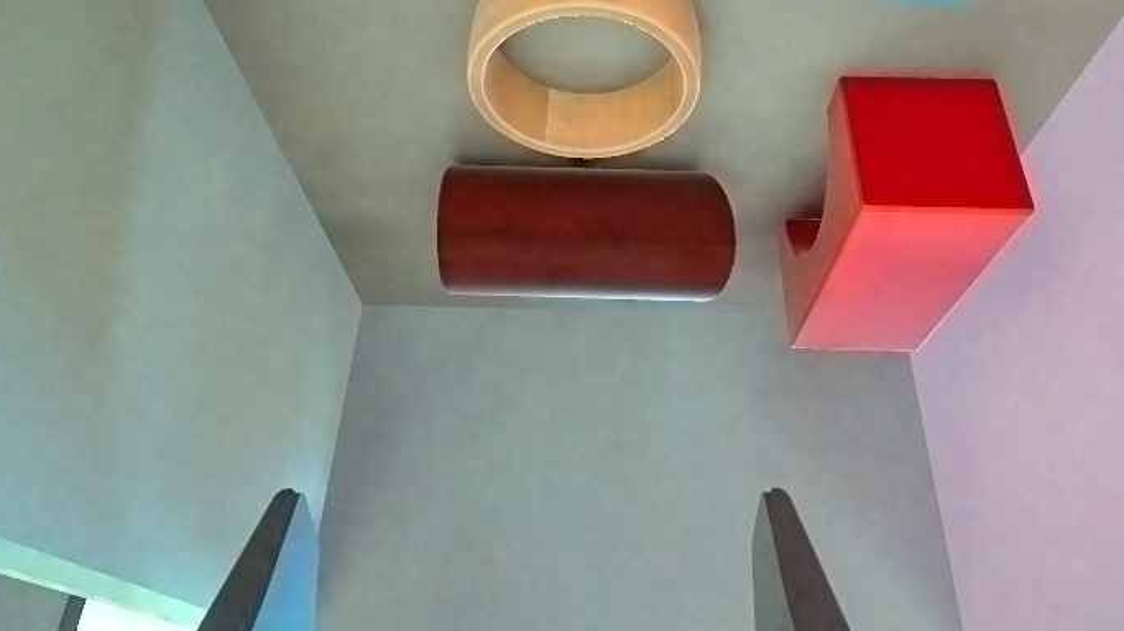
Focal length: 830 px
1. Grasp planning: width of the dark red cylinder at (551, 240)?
Around 2.7 cm across.
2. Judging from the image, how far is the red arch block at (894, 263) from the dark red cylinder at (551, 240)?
Somewhere around 6.6 cm.
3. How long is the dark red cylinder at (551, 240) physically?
Maybe 6.0 cm.
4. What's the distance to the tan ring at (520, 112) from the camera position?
Somewhere near 15.4 cm.
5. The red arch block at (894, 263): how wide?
Best guess: 3.5 cm.
